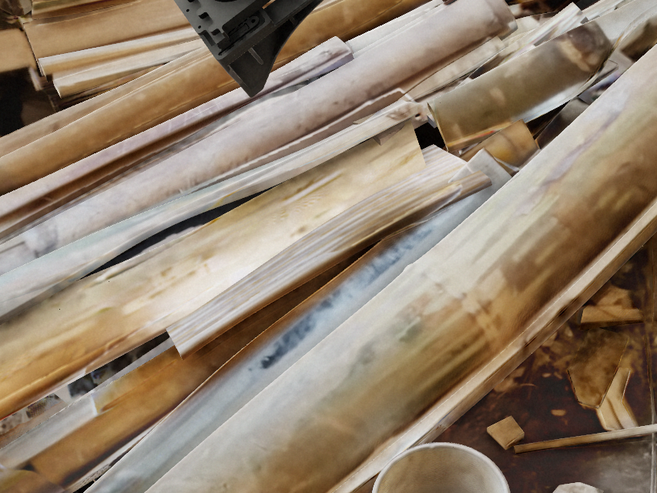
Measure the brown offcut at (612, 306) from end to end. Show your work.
Real span: about 4.2 cm
Edge pixels: (583, 310), (634, 304)
Span in pixels = sqrt((634 - 583)^2 + (310 - 304)^2) = 51 px
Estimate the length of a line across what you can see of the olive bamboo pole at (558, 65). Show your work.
Real span: about 5.0 cm
Edge pixels: (546, 41), (575, 97)
Span in pixels = sqrt((575 - 546)^2 + (97 - 41)^2) = 63 px
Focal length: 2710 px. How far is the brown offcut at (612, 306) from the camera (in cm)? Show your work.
Depth = focal length * real span / span in pixels = 2710 * 4.2 / 51 = 223.2 cm
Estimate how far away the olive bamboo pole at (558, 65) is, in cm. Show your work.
Depth = focal length * real span / span in pixels = 2710 * 5.0 / 63 = 215.1 cm
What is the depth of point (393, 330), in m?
1.997
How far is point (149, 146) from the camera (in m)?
2.147
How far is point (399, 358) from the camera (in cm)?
198.7
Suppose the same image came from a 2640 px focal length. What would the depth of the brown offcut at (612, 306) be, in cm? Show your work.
Depth = focal length * real span / span in pixels = 2640 * 4.2 / 51 = 217.4 cm
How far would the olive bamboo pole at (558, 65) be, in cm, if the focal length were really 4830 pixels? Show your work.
Depth = focal length * real span / span in pixels = 4830 * 5.0 / 63 = 383.3 cm
